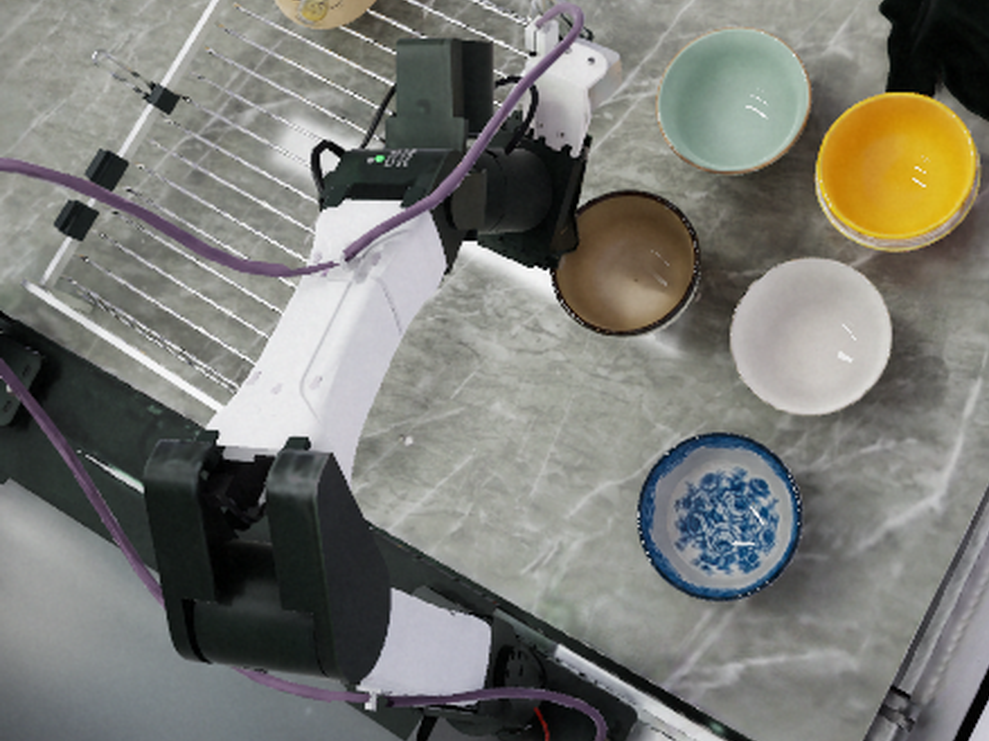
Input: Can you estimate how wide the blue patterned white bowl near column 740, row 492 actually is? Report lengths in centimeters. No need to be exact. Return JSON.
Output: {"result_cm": 12}
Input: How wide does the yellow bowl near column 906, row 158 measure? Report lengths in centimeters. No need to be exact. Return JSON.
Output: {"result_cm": 11}
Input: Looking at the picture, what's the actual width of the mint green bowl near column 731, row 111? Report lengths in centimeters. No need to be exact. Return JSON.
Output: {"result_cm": 12}
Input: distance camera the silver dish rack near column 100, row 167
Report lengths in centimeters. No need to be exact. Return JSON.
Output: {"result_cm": 112}
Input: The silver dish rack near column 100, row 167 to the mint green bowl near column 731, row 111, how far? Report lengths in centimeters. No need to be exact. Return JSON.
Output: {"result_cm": 53}
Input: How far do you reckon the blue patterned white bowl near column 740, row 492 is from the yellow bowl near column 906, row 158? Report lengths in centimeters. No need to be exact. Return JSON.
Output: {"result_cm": 28}
